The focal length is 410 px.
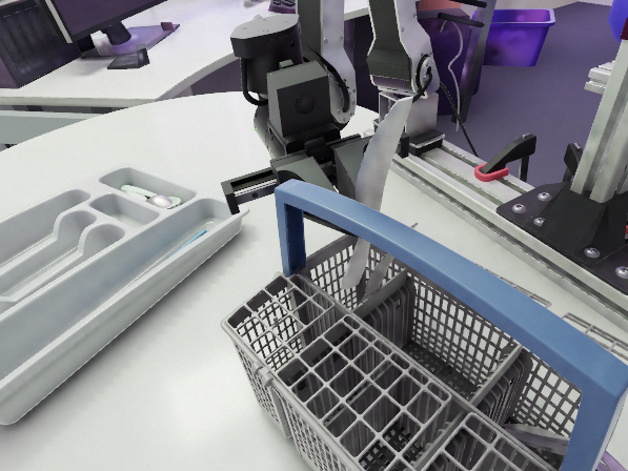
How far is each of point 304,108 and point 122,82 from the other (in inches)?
40.22

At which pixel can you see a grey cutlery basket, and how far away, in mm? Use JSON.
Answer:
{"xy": [372, 389], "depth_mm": 265}

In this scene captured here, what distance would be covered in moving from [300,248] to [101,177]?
1.547ft

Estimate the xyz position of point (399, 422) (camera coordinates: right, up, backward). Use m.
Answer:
(0.067, -0.148, -0.326)

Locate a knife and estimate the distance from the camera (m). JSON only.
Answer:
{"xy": [393, 122], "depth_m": 0.191}

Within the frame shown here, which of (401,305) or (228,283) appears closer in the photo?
(401,305)

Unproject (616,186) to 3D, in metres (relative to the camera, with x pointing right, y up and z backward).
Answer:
(0.286, 0.046, -0.386)

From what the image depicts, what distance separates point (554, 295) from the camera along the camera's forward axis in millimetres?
436

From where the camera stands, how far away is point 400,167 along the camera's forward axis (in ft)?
2.07

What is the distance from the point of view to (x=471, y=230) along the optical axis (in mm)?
527

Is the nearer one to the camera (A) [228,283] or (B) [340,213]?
(B) [340,213]

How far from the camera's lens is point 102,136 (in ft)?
2.87

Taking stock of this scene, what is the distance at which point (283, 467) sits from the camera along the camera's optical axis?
13.18 inches

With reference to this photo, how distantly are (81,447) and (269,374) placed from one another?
0.23 m

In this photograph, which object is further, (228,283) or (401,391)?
(228,283)

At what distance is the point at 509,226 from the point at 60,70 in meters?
1.41

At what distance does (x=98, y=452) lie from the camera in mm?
360

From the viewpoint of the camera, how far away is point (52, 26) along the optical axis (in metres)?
1.12

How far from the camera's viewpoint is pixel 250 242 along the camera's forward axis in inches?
21.86
